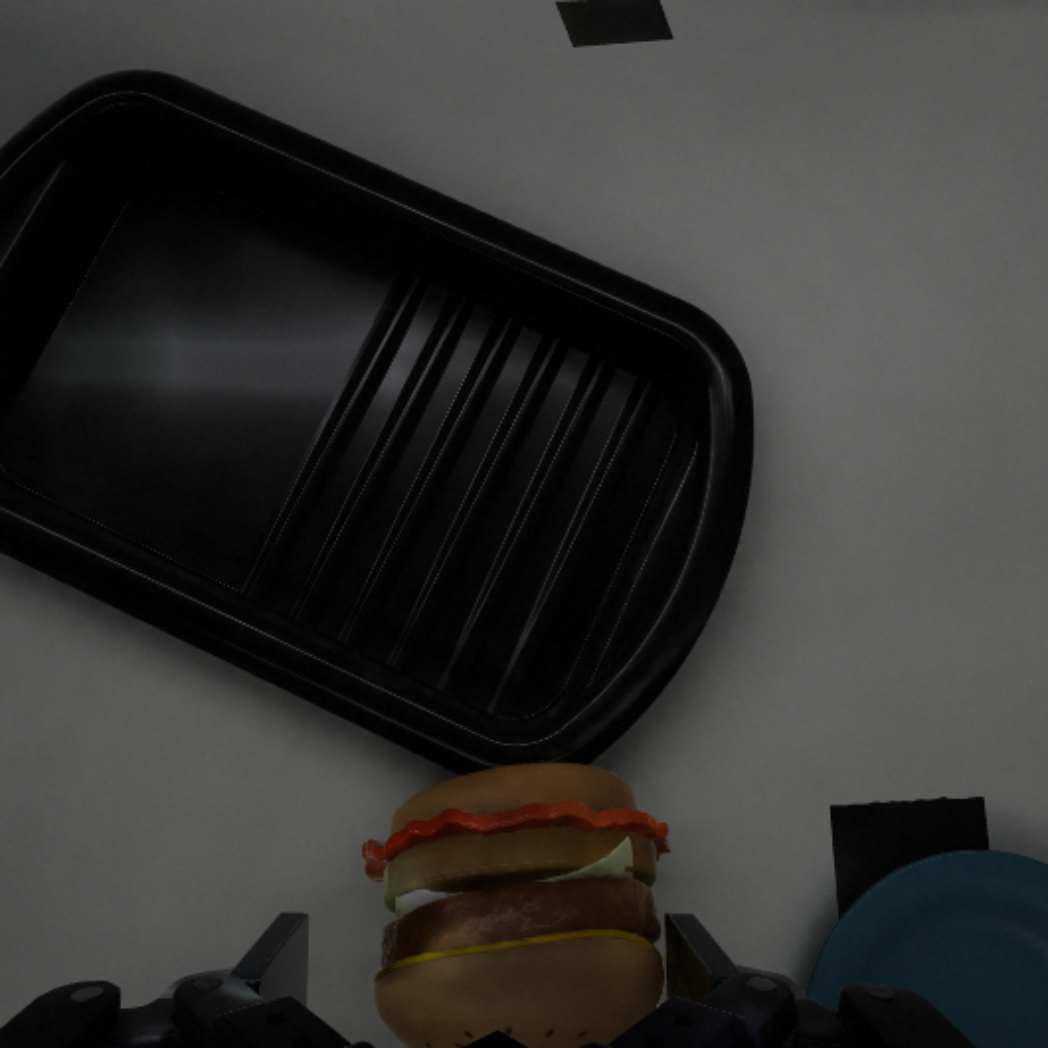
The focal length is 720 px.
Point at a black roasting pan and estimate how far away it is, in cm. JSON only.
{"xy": [493, 471], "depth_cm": 23.4}
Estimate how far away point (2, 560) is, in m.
0.235
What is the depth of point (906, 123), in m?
0.251
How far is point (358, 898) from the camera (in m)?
0.222
